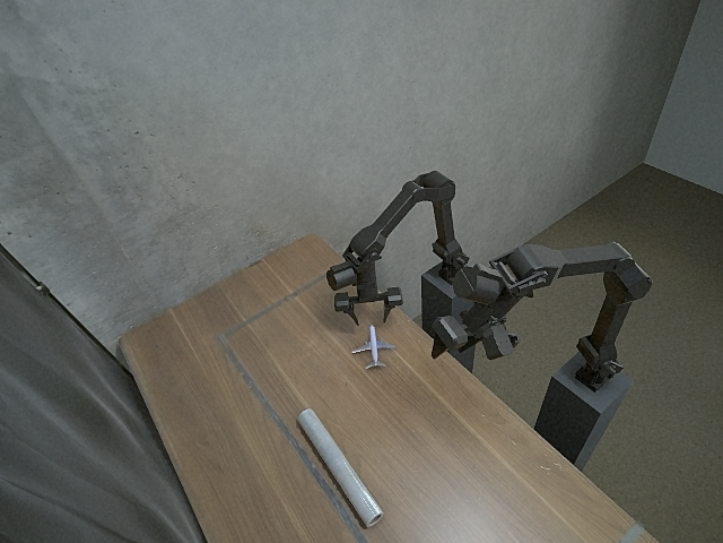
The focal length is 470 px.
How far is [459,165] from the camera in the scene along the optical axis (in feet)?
6.689

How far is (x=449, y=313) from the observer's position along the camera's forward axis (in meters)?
1.492

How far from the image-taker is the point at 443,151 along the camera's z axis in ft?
6.318

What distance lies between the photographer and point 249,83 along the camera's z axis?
1291mm

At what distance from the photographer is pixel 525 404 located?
82.17 inches

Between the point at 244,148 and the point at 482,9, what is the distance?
100.2 centimetres

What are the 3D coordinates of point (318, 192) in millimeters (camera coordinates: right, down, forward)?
(-154, -277, 1642)

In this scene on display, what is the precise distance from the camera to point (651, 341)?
2.249 meters

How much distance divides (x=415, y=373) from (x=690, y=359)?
5.444 feet

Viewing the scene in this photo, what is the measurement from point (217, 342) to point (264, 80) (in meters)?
0.773

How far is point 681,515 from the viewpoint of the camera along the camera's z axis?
1.719m

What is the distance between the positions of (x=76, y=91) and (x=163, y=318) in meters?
0.709

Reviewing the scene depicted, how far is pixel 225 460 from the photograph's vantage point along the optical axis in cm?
113.8

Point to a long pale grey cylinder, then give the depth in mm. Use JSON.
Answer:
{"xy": [341, 462], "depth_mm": 1063}

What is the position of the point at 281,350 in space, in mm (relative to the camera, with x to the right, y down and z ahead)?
(-232, 229, 1357)

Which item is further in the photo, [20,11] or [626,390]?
[626,390]

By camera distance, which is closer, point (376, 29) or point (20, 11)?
point (20, 11)

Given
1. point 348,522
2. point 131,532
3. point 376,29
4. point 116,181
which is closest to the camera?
point 131,532
